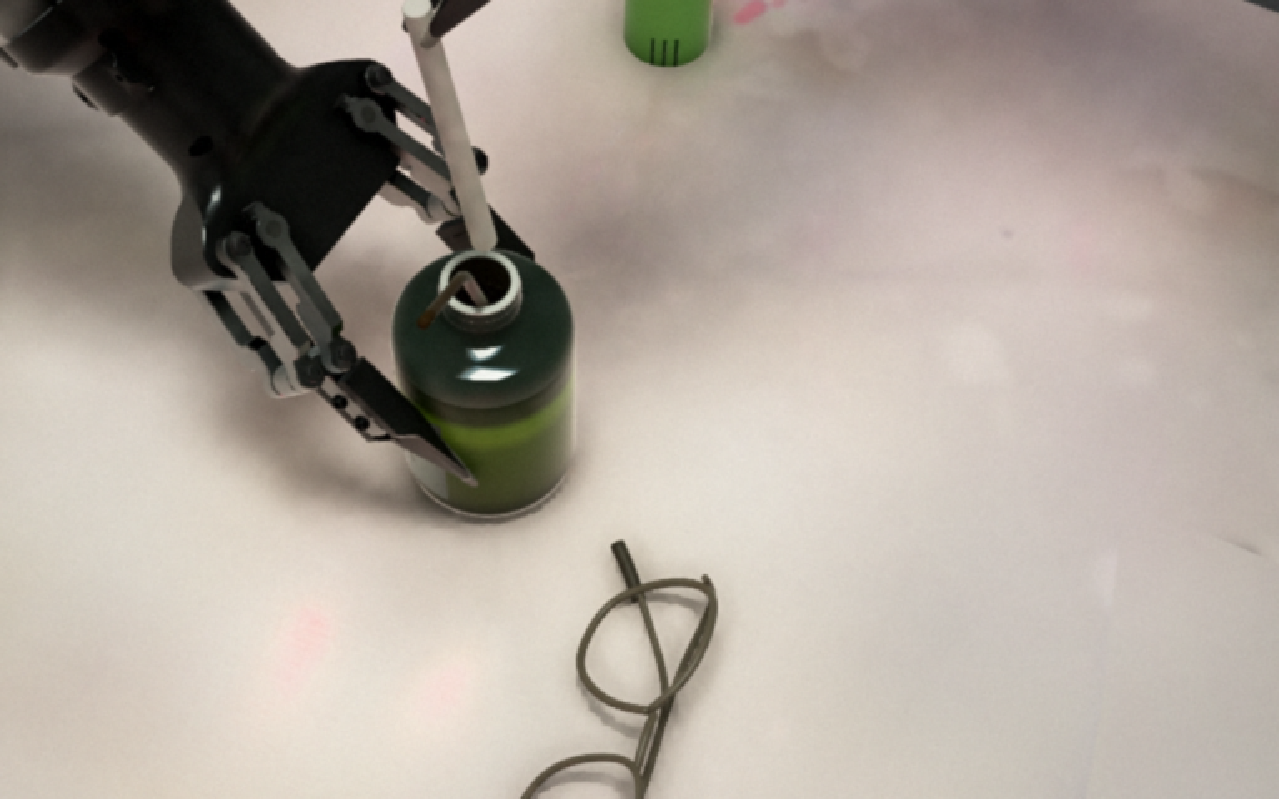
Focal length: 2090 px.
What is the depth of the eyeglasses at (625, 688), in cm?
66.9
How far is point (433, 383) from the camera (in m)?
0.650
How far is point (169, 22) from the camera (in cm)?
61.1
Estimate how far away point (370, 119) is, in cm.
65.6
